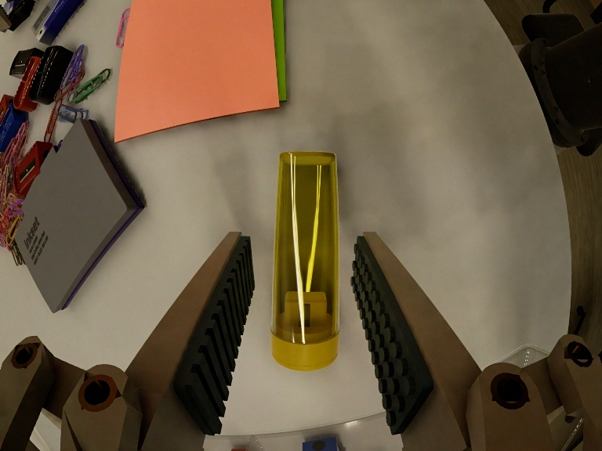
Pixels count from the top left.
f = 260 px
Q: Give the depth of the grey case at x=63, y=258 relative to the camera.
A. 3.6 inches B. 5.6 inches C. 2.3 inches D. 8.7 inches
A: A. 3.6 inches
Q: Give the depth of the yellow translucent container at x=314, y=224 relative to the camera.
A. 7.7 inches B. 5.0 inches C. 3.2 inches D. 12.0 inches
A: C. 3.2 inches
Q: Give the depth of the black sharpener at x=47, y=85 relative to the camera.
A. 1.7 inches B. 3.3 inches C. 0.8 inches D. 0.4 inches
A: B. 3.3 inches
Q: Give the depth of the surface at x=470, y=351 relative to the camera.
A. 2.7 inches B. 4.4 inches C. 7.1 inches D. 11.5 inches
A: B. 4.4 inches
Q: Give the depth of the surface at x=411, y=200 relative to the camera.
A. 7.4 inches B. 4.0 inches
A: B. 4.0 inches
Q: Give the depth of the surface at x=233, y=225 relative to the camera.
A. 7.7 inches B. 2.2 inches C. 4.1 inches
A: C. 4.1 inches
